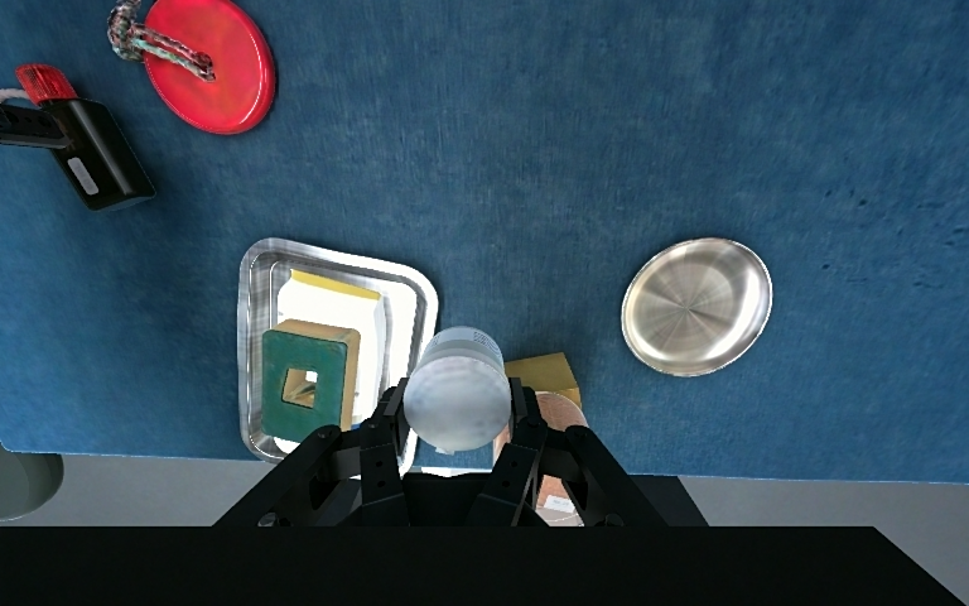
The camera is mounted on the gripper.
Comparing distances from the fingertips to the red disc seen at (208, 56) and to the metal plate seen at (668, 331), the shorter one belongs to the metal plate.
